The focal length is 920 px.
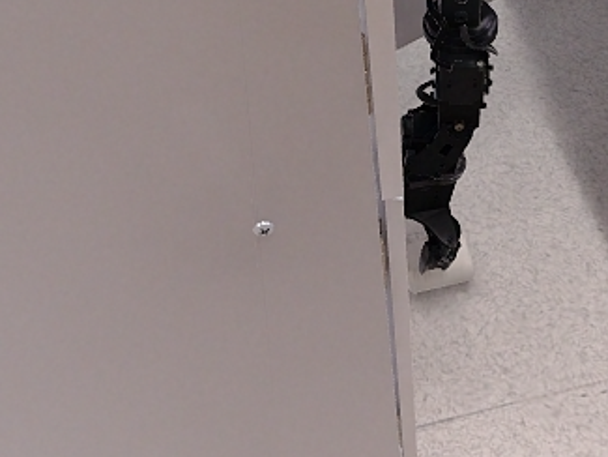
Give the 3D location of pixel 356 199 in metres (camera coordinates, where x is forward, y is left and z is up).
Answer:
(0.382, -0.022, 0.012)

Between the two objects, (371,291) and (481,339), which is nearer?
(371,291)

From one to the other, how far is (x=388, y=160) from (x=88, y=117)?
0.383 ft

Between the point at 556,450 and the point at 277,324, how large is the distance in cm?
36.4

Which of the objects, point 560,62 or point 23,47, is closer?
point 23,47

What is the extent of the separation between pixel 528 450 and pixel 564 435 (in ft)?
0.104

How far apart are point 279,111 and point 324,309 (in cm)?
14.2

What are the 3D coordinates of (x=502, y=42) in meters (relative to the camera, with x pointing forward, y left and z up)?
(0.990, -0.218, 0.205)

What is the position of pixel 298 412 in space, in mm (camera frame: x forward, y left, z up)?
(533, 3, -106)

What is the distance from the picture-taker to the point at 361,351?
0.487m

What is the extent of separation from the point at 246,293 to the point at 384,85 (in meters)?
0.137

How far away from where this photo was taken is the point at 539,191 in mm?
866

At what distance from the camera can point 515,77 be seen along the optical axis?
95.7 centimetres

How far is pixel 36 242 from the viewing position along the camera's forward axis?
374 mm

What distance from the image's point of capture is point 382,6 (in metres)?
0.301

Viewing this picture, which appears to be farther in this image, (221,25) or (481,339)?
(481,339)

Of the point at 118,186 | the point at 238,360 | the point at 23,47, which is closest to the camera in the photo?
the point at 23,47

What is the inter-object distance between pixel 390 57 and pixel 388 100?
0.022m

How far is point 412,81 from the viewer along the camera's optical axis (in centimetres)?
97.1

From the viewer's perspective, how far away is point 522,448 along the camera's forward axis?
28.47 inches

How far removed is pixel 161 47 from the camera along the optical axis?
30.2cm

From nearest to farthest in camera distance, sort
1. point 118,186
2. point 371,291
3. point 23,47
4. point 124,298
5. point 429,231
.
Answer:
point 23,47, point 118,186, point 124,298, point 371,291, point 429,231

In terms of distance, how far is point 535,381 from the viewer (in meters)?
0.755
